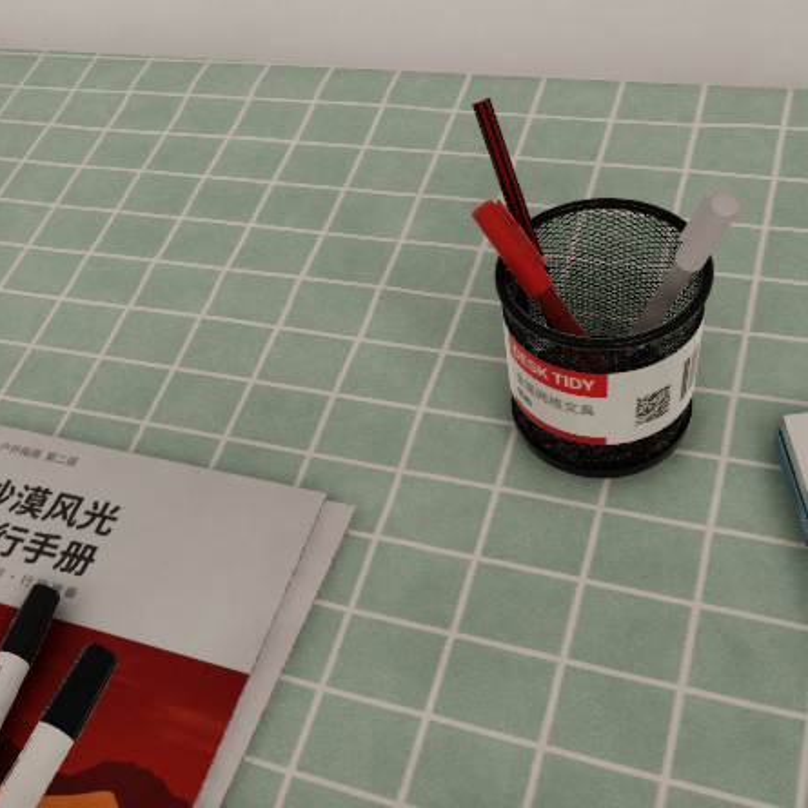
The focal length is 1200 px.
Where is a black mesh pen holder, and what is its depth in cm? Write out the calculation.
Position in the image: (583, 420)
Endpoints: (571, 473), (616, 198)
Apparent size = sqrt((616 - 571)**2 + (473 - 198)**2) = 279 px
True size ~ 12.6 cm
Depth = focal length * true size / apparent size = 1200 * 12.6 / 279 = 54.2 cm
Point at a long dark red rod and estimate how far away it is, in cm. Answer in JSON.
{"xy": [500, 158], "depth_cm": 51.2}
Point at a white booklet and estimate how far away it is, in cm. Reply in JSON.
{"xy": [216, 779], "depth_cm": 49.4}
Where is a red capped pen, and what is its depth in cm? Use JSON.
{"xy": [525, 253], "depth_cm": 51.0}
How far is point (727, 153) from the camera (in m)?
0.669
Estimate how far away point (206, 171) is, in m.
0.762
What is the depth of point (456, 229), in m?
0.678
